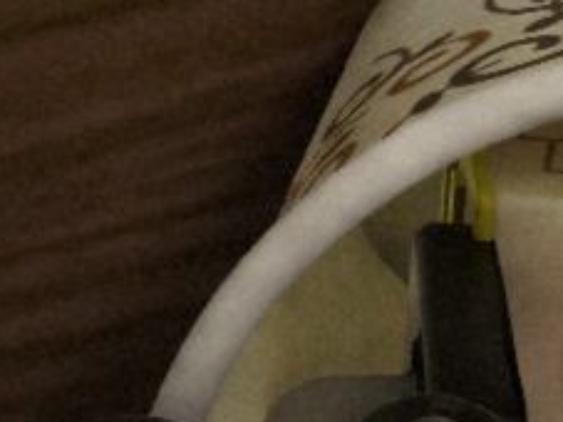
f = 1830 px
| point column 130, row 192 depth value | 25 cm. |
| point column 546, row 338 to point column 477, row 386 dist | 3 cm. |
| depth reading for point column 462, row 338 | 14 cm. |
